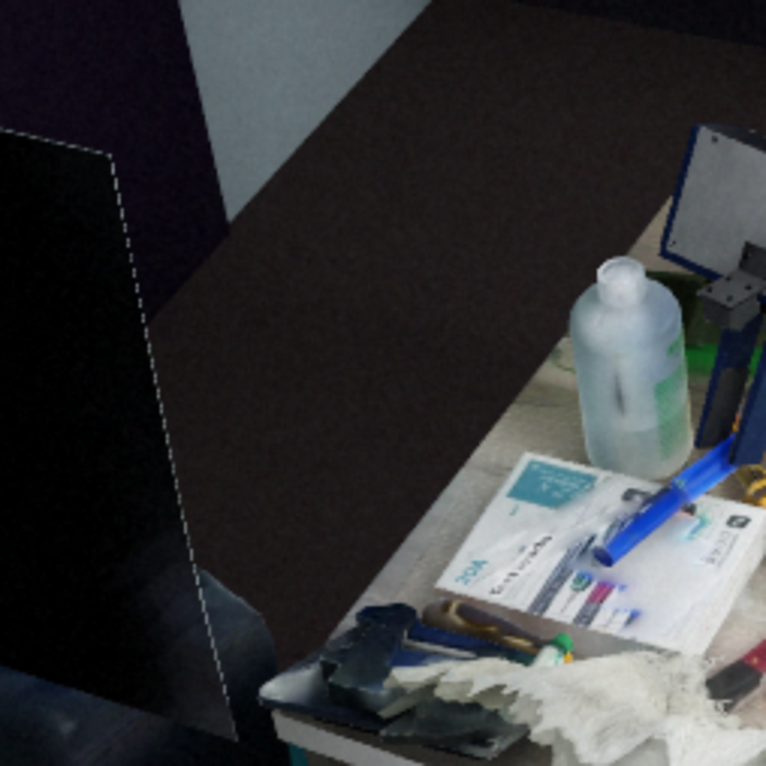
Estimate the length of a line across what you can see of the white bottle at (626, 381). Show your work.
True size ≈ 6.9 cm
Endpoints: (579, 387), (687, 375)
Size in the image = √((687 - 579)² + (387 - 375)²) = 109 px
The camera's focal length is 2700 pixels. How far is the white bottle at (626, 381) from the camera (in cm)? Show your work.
Distance from the camera = focal length · true size / size in the image = 2700 · 6.9 / 109 = 170.9 cm
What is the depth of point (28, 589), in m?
1.724
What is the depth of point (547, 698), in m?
1.535
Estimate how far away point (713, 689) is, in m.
1.622
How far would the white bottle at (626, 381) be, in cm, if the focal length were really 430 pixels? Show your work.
Distance from the camera = focal length · true size / size in the image = 430 · 6.9 / 109 = 27.2 cm
